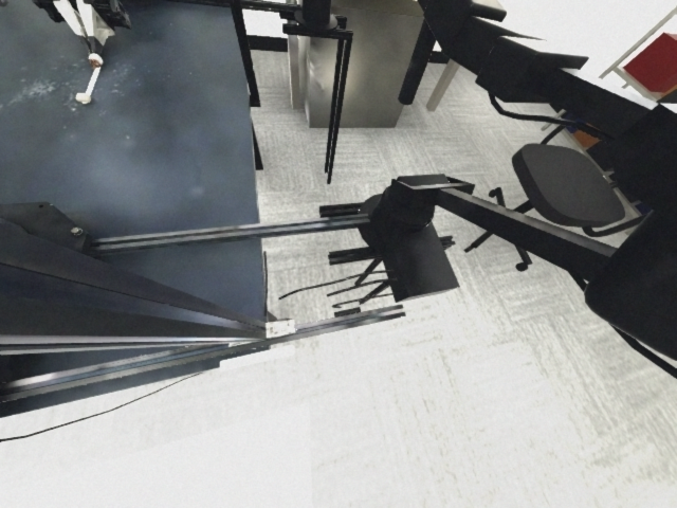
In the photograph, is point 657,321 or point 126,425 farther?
point 126,425

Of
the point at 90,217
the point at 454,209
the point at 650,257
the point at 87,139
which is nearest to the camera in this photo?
the point at 650,257

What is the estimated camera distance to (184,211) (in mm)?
362

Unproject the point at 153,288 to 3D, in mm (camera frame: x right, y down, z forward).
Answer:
(-66, 12, 72)

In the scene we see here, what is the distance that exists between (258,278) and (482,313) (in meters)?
1.314

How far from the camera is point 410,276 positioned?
0.312 m

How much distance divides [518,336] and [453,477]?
2.555 feet

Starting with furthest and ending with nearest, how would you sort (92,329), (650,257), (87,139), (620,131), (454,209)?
1. (87,139)
2. (454,209)
3. (620,131)
4. (650,257)
5. (92,329)

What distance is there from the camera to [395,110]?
5.176 ft

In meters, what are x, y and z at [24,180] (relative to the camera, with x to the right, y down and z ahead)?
(-0.530, -0.124, 0.342)

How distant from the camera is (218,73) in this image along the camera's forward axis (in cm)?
52.3

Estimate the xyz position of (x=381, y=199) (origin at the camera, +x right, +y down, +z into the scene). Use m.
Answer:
(0.073, -0.092, 0.343)

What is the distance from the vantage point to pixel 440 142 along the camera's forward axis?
173.4 centimetres

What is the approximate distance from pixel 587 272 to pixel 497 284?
4.611ft

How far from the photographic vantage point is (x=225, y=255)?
341 millimetres

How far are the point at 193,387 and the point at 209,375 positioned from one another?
7.2 centimetres

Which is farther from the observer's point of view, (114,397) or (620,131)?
(114,397)

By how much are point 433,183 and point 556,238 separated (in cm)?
17.4

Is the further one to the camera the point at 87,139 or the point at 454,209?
the point at 87,139

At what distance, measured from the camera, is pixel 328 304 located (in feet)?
3.492

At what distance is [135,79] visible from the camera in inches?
18.58

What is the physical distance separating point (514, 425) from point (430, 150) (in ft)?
5.961

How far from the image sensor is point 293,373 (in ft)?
3.023
